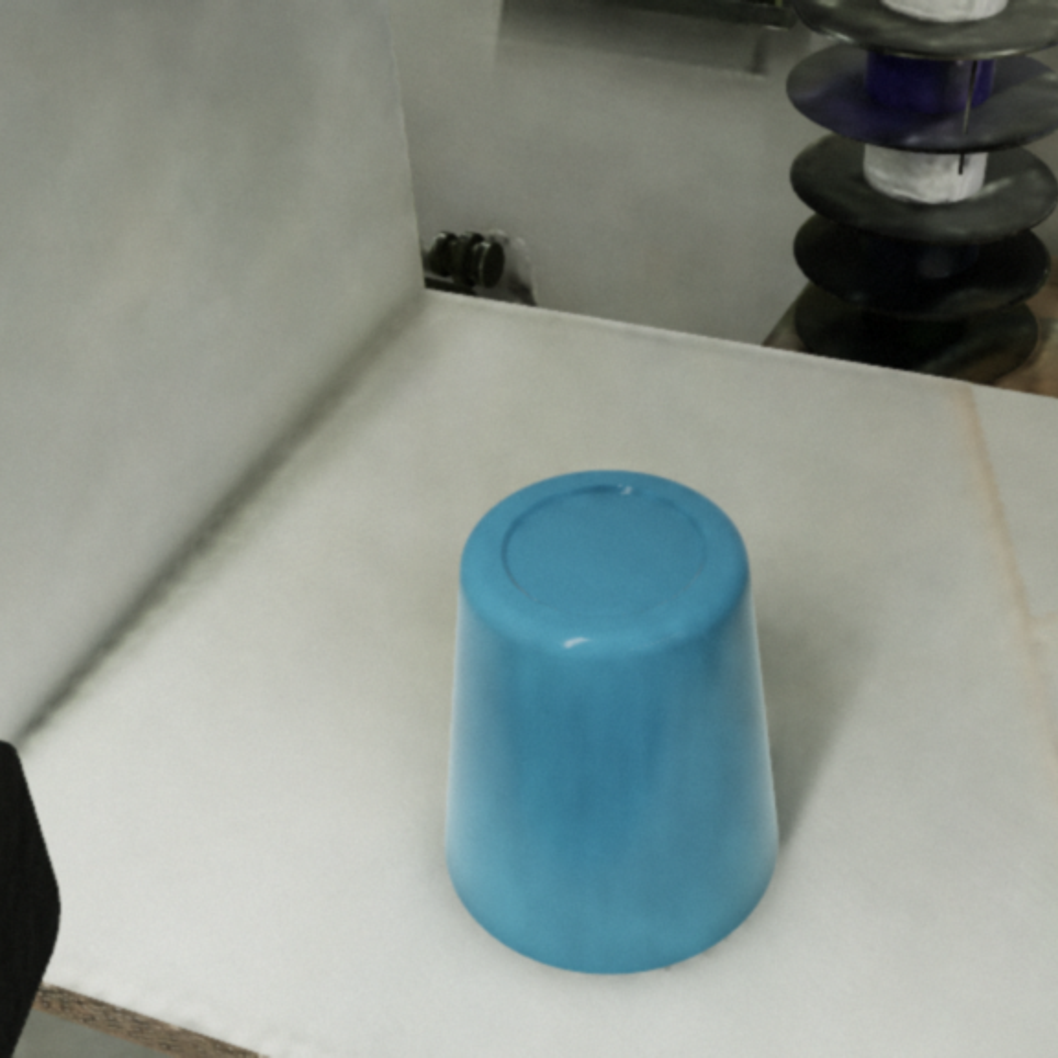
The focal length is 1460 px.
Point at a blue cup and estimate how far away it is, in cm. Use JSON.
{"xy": [643, 869], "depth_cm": 29.3}
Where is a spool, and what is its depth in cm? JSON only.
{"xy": [943, 122], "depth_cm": 105.6}
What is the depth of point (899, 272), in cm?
116.2
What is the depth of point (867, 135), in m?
1.042
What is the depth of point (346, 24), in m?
0.449
